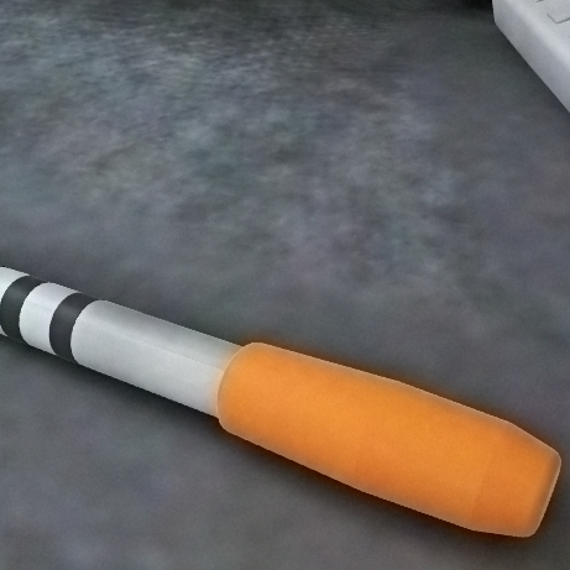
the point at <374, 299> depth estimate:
146 mm.
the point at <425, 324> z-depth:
141 mm.
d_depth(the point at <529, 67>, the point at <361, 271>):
65 mm.
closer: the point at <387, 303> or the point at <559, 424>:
The point at <559, 424>.
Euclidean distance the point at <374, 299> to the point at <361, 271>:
8 mm.
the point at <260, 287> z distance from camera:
150 mm.
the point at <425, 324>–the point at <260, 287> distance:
33 mm.
